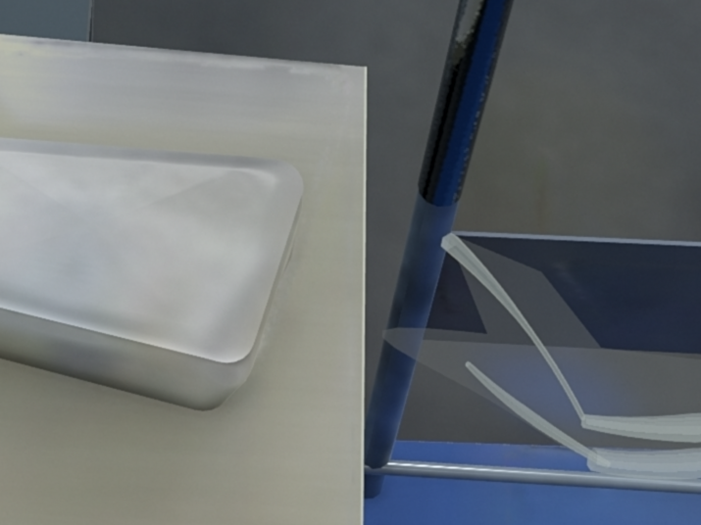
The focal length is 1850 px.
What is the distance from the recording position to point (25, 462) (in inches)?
36.19

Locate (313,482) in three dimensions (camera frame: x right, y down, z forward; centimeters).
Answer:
(-1.9, 11.1, 93.6)

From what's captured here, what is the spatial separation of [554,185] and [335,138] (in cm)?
92.3

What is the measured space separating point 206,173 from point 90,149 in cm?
6.1

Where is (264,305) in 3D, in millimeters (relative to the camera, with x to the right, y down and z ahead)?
(-43, 21, 927)

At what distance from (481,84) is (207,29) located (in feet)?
3.192

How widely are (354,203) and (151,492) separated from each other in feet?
0.677

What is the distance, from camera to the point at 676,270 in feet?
4.111

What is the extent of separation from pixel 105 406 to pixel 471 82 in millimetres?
277

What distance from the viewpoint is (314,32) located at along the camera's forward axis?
1996mm

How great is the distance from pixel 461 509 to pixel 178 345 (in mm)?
684

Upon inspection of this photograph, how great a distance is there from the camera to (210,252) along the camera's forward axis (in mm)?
933

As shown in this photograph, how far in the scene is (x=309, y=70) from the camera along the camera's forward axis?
41.91 inches

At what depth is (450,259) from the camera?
1.232 m

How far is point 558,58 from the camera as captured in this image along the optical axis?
79.71 inches

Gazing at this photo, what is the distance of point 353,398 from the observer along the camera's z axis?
963 mm

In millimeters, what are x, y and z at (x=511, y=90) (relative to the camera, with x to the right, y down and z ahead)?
(172, -184, 1994)

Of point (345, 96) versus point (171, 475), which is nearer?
point (171, 475)

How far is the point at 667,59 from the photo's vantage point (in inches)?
80.51
